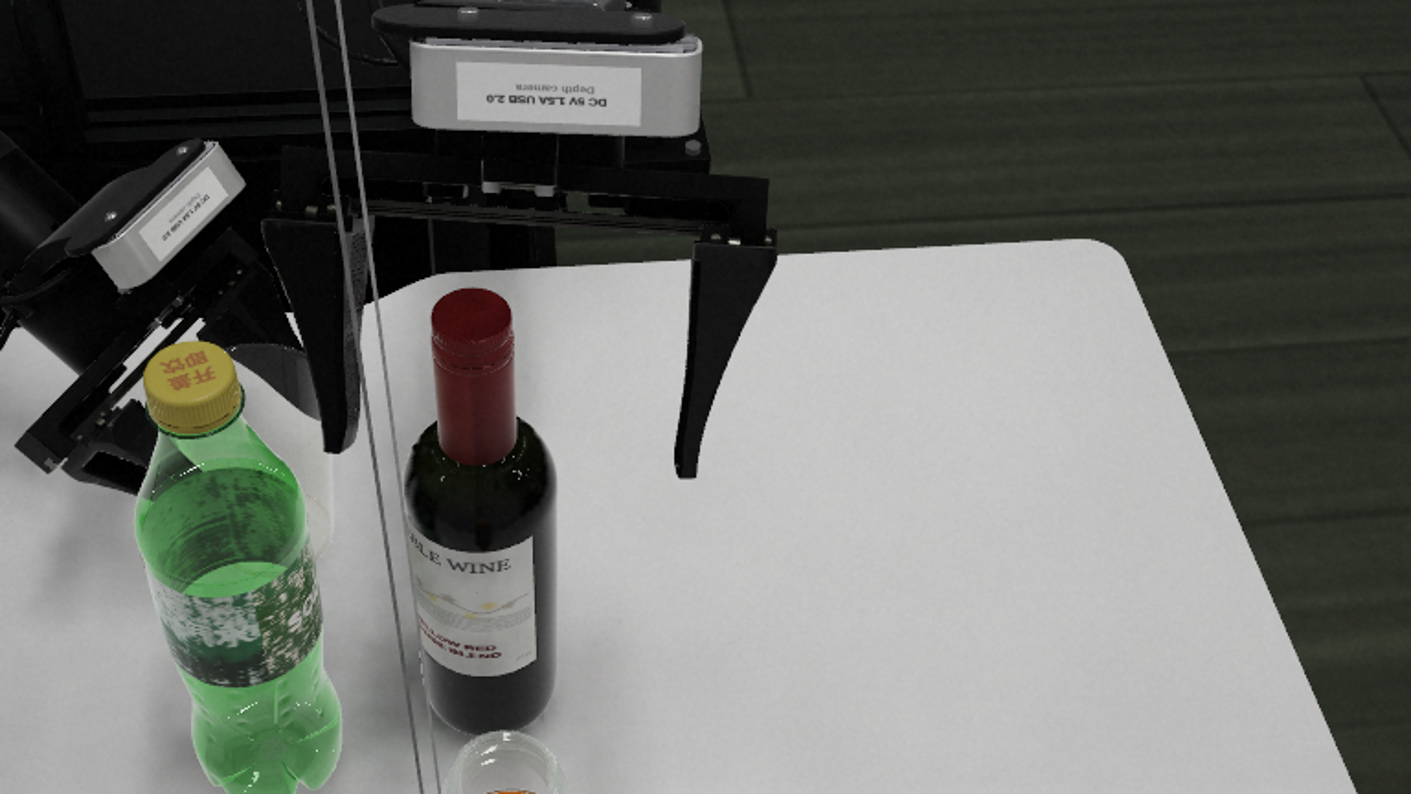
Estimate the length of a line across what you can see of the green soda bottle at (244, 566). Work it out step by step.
Real size: about 6.0 cm
Edge pixels: (149, 583), (313, 554)
Apparent size = sqrt((313 - 149)^2 + (583 - 554)^2) = 167 px
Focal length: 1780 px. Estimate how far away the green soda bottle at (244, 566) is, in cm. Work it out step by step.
Distance from the camera = focal length * real size / apparent size = 1780 * 6.0 / 167 = 64.0 cm
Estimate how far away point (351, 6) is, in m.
1.170
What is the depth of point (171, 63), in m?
1.118
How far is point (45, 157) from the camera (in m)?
1.075
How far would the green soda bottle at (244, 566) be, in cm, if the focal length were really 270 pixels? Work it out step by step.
Distance from the camera = focal length * real size / apparent size = 270 * 6.0 / 167 = 9.7 cm
